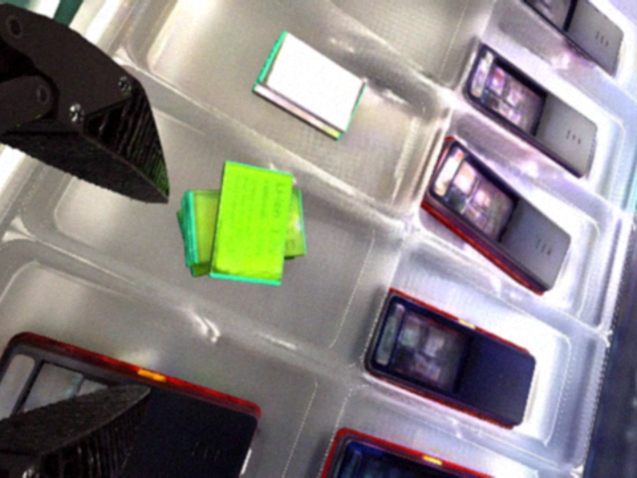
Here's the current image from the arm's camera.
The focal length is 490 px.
Which lies at the greater depth: the white battery seen at [335, 97] or point [29, 221]? -> The white battery seen at [335, 97]
How far is it from point [29, 221] over to the white battery seen at [335, 97]? -> Approx. 0.166 m
I'd like the distance from the camera to the green battery seen at [264, 197]. -> Approx. 0.242 m
Check: point [262, 88] nearer than 0.5 m to camera? -> Yep
the depth at point [140, 229]? -> Approx. 0.247 m
Seen from the camera, which is farther off, point [597, 389] or point [264, 418]? -> Point [597, 389]
